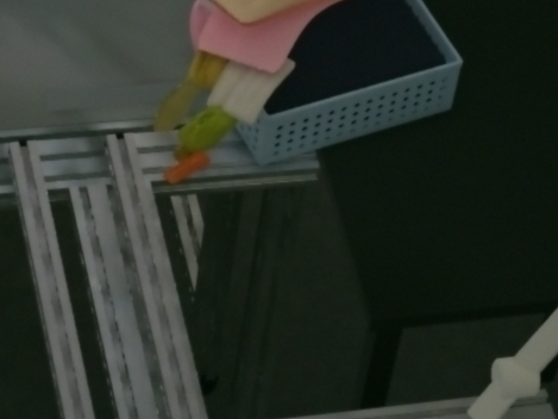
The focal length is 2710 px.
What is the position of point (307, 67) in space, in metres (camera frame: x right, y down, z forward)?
(0.031, -0.156, 2.980)

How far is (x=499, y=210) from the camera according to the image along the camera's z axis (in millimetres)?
2973

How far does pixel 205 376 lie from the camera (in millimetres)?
3732

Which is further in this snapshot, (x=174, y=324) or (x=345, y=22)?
(x=345, y=22)

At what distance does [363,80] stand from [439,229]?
0.605ft

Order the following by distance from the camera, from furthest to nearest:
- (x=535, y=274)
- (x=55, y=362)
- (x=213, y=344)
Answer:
(x=213, y=344) > (x=535, y=274) > (x=55, y=362)

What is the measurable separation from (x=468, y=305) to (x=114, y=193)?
398 millimetres

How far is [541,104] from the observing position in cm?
308.2

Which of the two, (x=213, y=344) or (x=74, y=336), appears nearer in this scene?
(x=74, y=336)

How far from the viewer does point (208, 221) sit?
3.481 meters

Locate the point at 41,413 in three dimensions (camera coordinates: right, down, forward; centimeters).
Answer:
(-32.3, 27.7, 367.8)

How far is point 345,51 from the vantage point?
3.001 m

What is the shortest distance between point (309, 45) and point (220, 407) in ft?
2.805

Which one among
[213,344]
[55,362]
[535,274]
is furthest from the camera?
[213,344]

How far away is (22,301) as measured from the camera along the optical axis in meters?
3.797

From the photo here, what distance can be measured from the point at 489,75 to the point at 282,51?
312mm

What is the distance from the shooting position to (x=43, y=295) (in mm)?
2791

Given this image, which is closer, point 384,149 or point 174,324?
point 174,324

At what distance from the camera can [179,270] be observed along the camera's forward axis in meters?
3.863

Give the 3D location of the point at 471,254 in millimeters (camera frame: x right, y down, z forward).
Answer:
(208, 48, 2928)

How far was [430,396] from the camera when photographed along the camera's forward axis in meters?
3.768

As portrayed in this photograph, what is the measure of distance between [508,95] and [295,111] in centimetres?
29.0

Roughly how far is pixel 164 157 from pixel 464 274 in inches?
13.93
